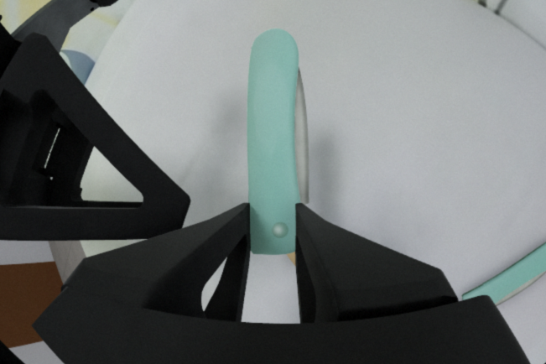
(1) How wide should I open the fingers to get around the green folding knife near (274, 211)? Tell me briefly.
Solution: About 1.0 inches across.
(2) the depth at the green folding knife near (274, 211)? Tell me briefly.
Solution: Looks like 4.0 inches.
